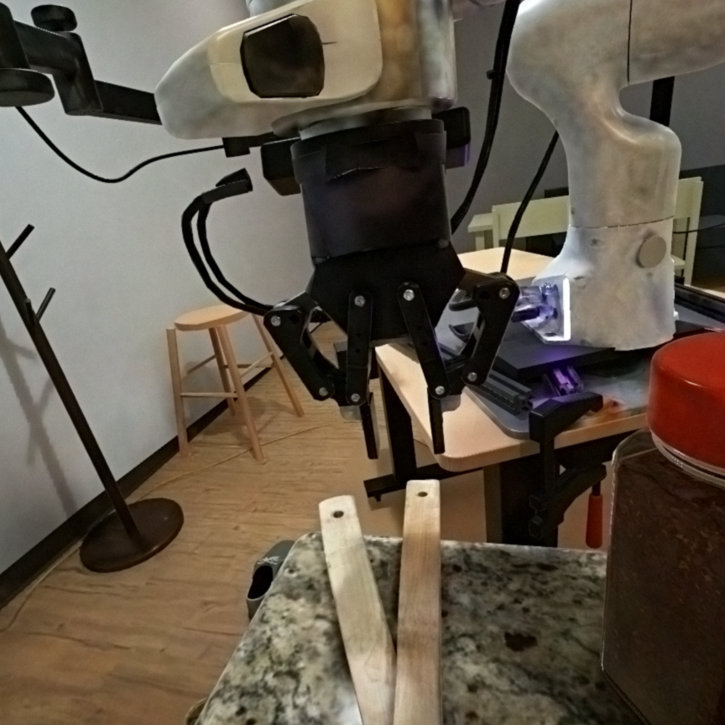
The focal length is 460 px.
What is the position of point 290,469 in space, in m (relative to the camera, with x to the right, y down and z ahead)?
(-0.309, 0.467, 1.975)

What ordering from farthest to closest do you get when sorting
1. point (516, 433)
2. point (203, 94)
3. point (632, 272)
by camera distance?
point (632, 272) → point (516, 433) → point (203, 94)

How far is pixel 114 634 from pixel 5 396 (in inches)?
33.41

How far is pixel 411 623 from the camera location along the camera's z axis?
217 millimetres

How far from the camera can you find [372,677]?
0.655 feet

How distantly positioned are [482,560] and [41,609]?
1723 mm

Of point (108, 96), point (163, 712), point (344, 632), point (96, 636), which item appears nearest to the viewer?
point (344, 632)

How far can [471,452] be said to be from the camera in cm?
47.1

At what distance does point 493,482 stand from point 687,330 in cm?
30.0

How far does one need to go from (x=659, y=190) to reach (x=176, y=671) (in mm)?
1417

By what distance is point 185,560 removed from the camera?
60.42 inches

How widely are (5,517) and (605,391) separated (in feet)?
5.920

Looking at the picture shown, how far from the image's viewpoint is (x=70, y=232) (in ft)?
5.907

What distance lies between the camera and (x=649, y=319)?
1.769ft

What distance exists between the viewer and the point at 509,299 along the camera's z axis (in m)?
0.235

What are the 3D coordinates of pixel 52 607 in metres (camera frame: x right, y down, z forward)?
(-0.982, 0.778, 1.427)

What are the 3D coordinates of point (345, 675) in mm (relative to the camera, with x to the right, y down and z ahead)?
(-8, 148, 211)

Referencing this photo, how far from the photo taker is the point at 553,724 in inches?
7.04

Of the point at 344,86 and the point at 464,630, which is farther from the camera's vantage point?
the point at 464,630

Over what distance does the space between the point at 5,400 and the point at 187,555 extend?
0.791m

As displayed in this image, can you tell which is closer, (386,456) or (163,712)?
(163,712)

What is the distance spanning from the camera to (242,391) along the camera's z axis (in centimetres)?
201.6

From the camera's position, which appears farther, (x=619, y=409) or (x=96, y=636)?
(x=96, y=636)
